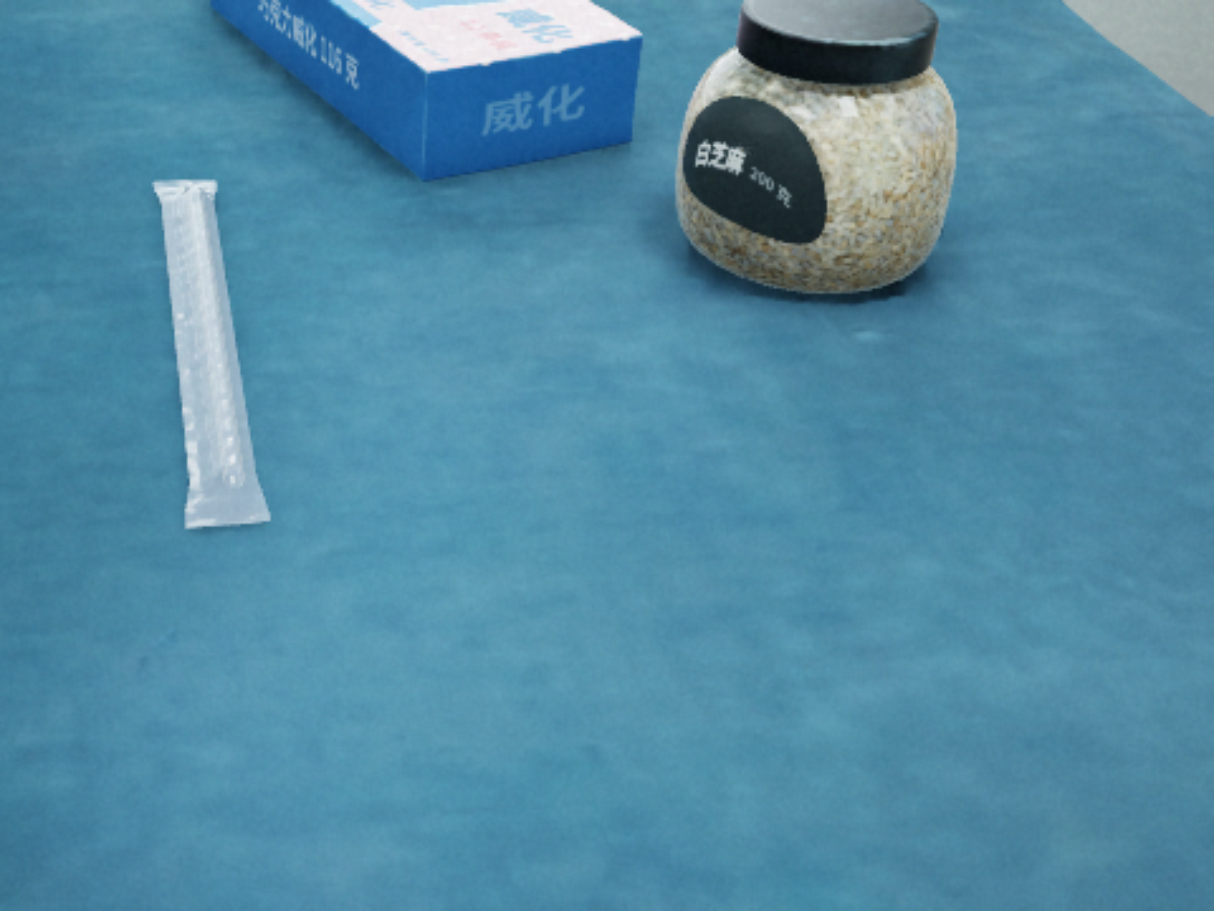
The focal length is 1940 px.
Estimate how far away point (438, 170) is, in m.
0.75
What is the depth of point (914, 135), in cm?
64.7
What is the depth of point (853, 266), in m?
0.66
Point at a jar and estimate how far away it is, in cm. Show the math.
Location: (742, 178)
Opposite edges: (678, 160), (950, 188)
Size in pixels = sqrt((950 - 678)^2 + (188 - 160)^2) = 273 px
Actual size ≈ 9.3 cm
Distance from the camera = focal length * actual size / size in pixels = 1940 * 9.3 / 273 = 66.1 cm
